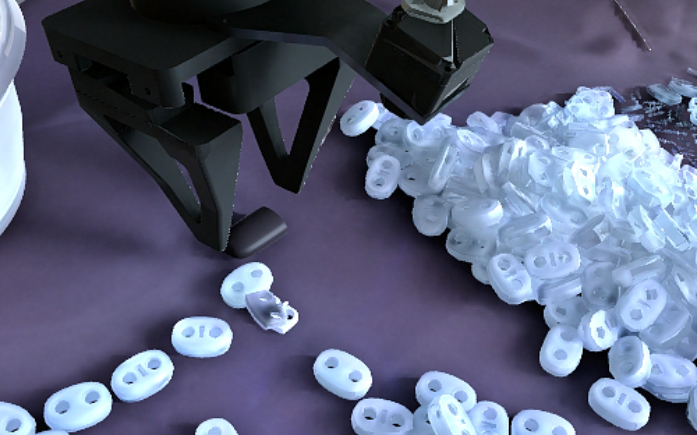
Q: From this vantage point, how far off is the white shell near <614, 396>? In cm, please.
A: About 29.3 cm.
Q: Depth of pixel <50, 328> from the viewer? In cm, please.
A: About 30.2 cm.
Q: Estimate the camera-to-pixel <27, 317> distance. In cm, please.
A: About 30.5 cm.
